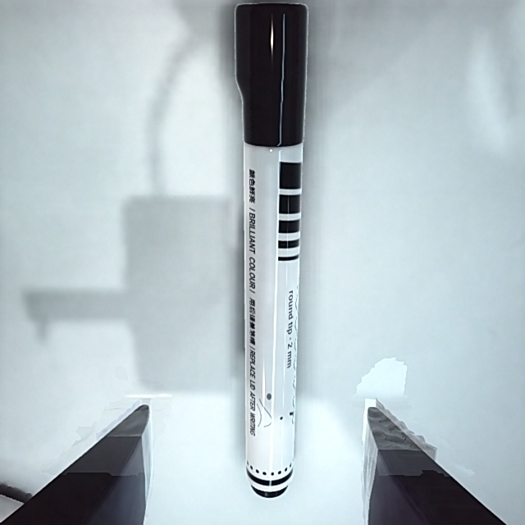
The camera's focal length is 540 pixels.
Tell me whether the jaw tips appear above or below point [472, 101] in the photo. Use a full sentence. In the photo, the jaw tips are below point [472, 101].
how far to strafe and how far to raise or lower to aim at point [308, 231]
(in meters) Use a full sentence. Pointing the fingers straight at point [308, 231] calls for a shift of 0.014m right and 0.019m up.
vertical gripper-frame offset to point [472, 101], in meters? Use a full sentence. In the gripper frame, the vertical correction needed to align with point [472, 101] is 0.055m up.
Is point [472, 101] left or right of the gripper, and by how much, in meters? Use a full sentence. The side offset from the fingertips to point [472, 101] works out to 0.054m right.
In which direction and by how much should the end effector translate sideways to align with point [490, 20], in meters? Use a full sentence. The left/right displacement of point [490, 20] relative to the tool tip is 0.056m right.
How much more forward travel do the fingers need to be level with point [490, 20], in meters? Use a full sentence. Measured along the approach axis, the fingertips are short of point [490, 20] by 0.058m.
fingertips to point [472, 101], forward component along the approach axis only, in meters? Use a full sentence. Only counting the approach direction, point [472, 101] is forward of the fingertip plane by 0.058m.
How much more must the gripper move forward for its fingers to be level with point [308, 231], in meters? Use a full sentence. Along where the gripper points, the separation between its tips and point [308, 231] is 0.059m.
